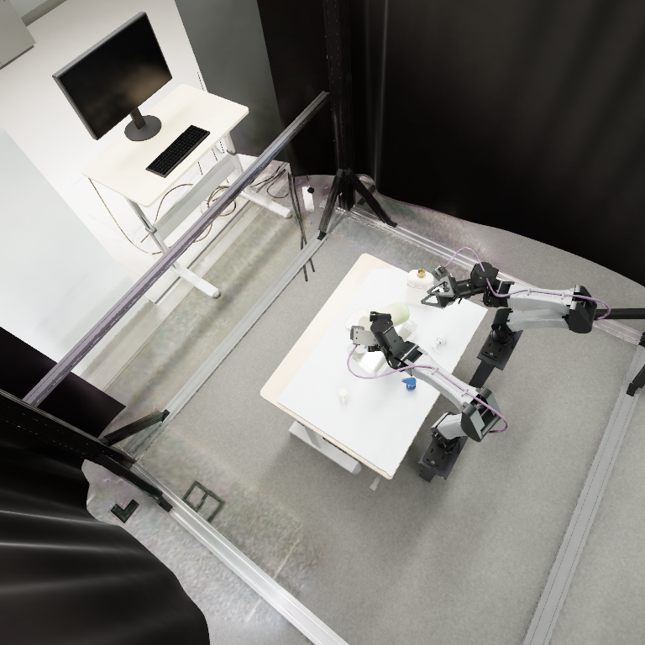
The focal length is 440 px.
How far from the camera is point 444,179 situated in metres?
2.551

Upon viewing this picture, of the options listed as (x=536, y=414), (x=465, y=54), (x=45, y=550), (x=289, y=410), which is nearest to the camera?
(x=45, y=550)

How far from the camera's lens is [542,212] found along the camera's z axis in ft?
7.910

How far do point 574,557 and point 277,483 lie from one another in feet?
4.272

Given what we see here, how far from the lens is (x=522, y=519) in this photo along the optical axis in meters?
1.915

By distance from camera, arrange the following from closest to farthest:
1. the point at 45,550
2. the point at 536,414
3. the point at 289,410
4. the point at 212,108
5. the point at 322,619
1. the point at 45,550
2. the point at 289,410
3. the point at 322,619
4. the point at 536,414
5. the point at 212,108

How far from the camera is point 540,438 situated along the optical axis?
2.068 m

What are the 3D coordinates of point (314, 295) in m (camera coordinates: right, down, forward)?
(-0.047, -0.160, 2.569)

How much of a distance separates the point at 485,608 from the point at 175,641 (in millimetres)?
1201

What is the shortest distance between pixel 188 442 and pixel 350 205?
1711mm

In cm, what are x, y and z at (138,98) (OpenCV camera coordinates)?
(-91.4, -111.5, 218.0)

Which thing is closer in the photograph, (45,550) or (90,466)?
(45,550)

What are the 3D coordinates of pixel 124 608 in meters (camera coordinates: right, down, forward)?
(-0.614, 0.888, 1.359)

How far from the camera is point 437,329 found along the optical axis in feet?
5.702

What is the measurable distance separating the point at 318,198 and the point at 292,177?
281 millimetres

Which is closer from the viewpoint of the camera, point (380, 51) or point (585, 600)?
point (585, 600)

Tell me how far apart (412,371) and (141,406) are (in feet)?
5.547

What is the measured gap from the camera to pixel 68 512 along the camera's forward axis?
1.803 metres

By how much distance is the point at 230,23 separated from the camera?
2.346 m

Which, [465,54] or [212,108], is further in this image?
[212,108]

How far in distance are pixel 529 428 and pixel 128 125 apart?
8.429 feet

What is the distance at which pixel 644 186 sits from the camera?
2.002 meters

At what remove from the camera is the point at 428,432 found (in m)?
2.130
